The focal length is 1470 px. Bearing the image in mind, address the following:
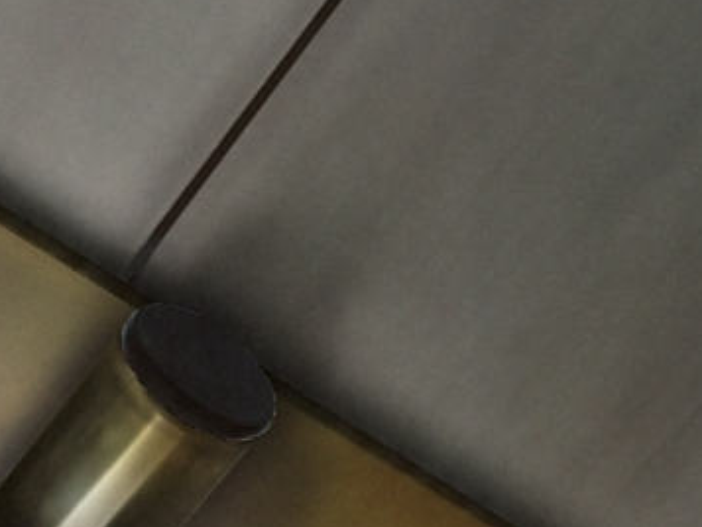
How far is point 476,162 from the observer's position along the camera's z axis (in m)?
0.09

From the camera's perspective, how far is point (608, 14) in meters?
0.09

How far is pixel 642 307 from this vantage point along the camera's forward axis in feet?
0.32

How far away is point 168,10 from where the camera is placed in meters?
0.09

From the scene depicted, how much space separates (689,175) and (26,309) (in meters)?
0.04

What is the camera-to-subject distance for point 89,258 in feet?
0.31

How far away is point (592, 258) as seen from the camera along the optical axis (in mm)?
96

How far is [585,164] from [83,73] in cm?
3.2

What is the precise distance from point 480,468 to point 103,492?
28 mm

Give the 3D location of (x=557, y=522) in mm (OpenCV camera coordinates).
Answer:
(15, 19, 105)

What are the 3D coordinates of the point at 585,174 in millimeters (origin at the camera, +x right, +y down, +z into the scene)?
(15, -6, 93)

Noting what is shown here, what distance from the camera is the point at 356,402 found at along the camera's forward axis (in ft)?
0.33

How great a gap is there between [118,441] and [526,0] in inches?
1.41

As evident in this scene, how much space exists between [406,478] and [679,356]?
2.0cm

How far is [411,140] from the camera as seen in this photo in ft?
0.30

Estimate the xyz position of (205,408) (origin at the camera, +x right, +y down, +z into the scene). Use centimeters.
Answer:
(-0.9, 0.9, 8.7)

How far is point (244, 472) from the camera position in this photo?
100 mm
